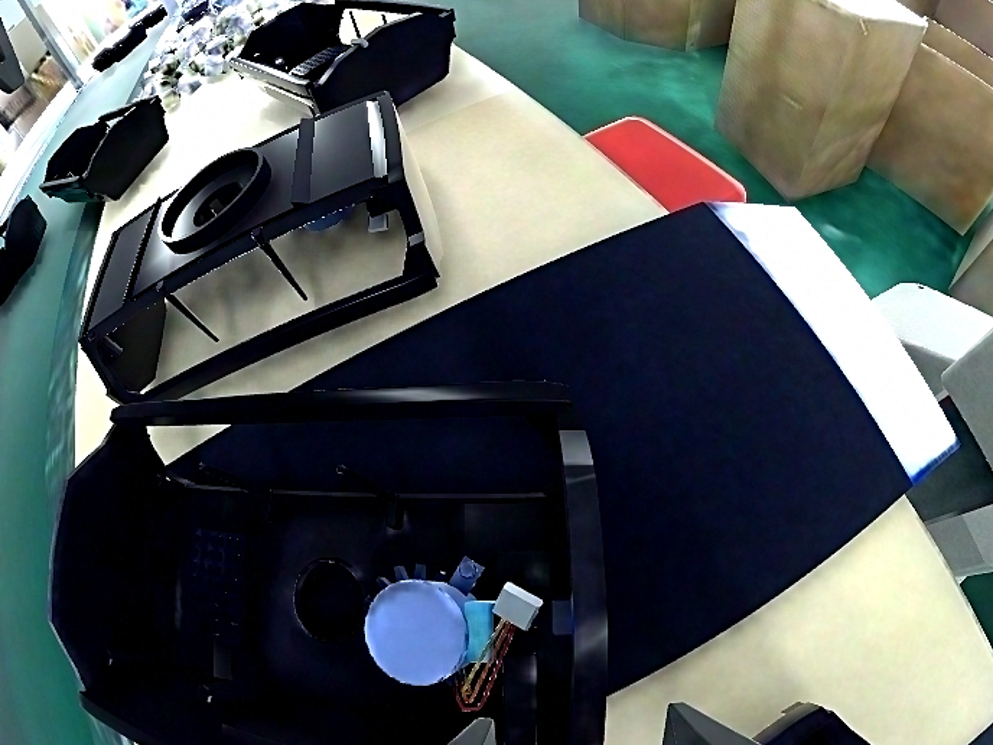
Check: the black fan housing seen at (x=244, y=685) lies to the left of the end effector? Answer in JSON.
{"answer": true}
In which direction and by how much should the end effector translate sideways to align with the spot at pixel (x=222, y=549) in metres? Answer in JSON. Positive means left.
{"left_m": 0.128}
How far left or right of the fingertips is the spot at pixel (x=221, y=456) in metres? Answer in JSON. Positive means left.
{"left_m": 0.158}
Can you see if the spot at pixel (x=380, y=376) is left of the fingertips? Answer in JSON.
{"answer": true}
Looking down the gripper's axis, how far ahead of the tips is the black fan housing seen at (x=244, y=685) in metres? Answer in JSON.
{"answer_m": 0.042}
State the up/down offset of the spot at pixel (x=222, y=549) from the gripper's pointing line in the tool frame. I need it in metres. Answer in JSON. Positive means up.
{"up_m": 0.005}
How far in the gripper's pointing direction does the spot at pixel (x=222, y=549) lie beyond the fingertips in metres? Answer in JSON.
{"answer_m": 0.069}
